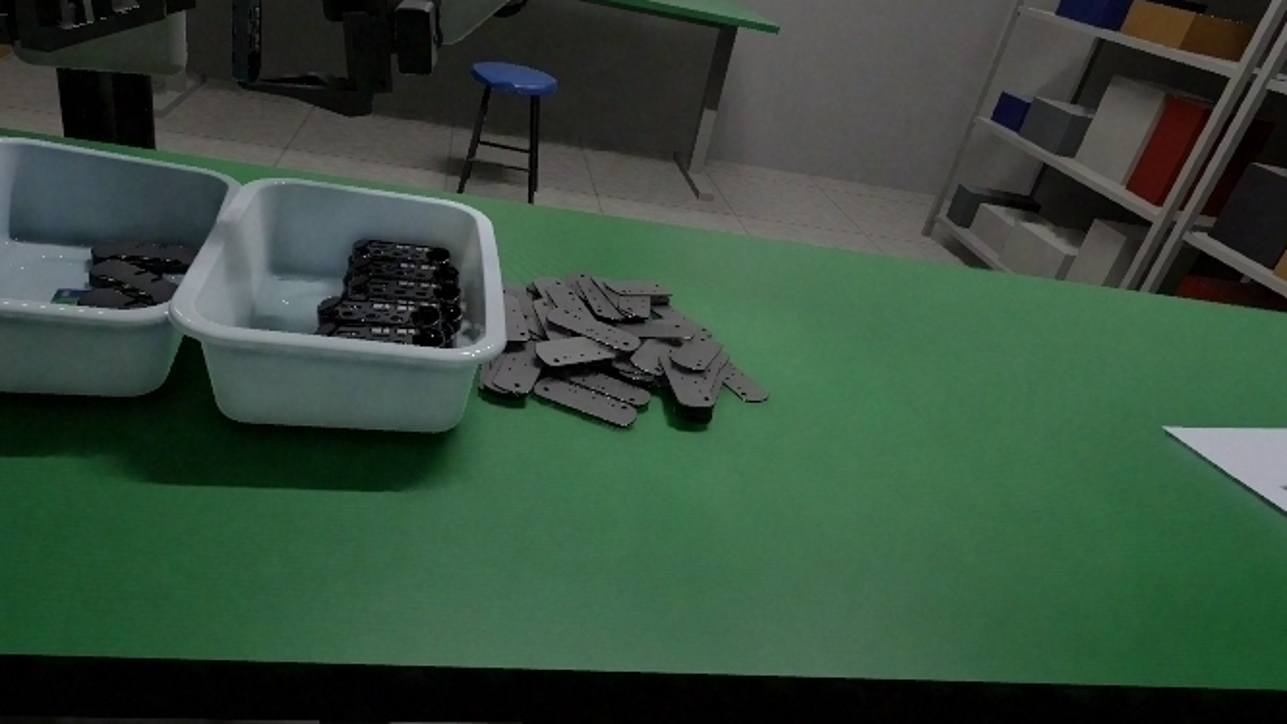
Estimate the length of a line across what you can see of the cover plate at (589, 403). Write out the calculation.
Actual size ~ 8.4 cm
Opposite edges: (536, 384), (634, 420)
Size in pixels = sqrt((634 - 536)**2 + (420 - 384)**2) = 104 px
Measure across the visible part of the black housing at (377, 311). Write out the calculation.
Actual size ~ 8.5 cm
Opposite edges: (317, 310), (441, 314)
Size in pixels = sqrt((441 - 317)**2 + (314 - 310)**2) = 124 px
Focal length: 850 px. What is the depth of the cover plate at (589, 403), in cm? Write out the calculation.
Distance from the camera = focal length * actual size / size in pixels = 850 * 8.4 / 104 = 68.7 cm
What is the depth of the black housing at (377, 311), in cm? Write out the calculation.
Distance from the camera = focal length * actual size / size in pixels = 850 * 8.5 / 124 = 58.3 cm
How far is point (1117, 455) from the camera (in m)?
0.79
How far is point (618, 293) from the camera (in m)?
0.82
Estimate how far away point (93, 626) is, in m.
0.42
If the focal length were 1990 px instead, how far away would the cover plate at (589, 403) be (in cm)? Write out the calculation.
Distance from the camera = focal length * actual size / size in pixels = 1990 * 8.4 / 104 = 160.7 cm
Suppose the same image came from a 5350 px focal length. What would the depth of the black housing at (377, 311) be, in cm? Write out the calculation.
Distance from the camera = focal length * actual size / size in pixels = 5350 * 8.5 / 124 = 366.7 cm
